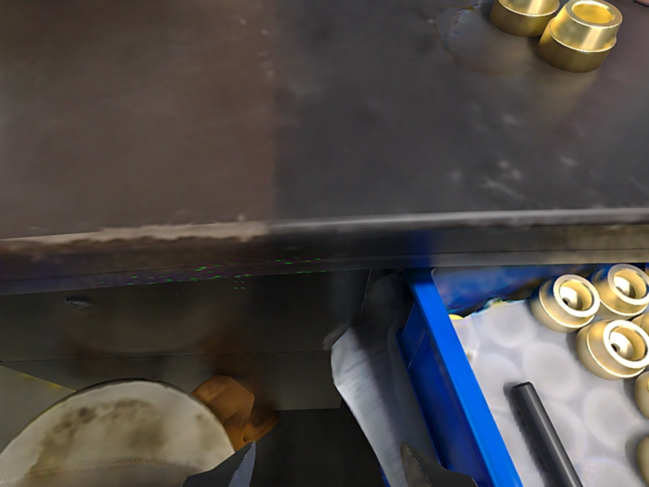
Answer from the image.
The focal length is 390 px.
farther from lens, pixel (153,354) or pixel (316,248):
pixel (153,354)
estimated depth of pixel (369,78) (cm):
23.9
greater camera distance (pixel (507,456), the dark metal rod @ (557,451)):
dark metal rod @ (557,451)
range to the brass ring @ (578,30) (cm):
22.6
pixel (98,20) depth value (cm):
27.1
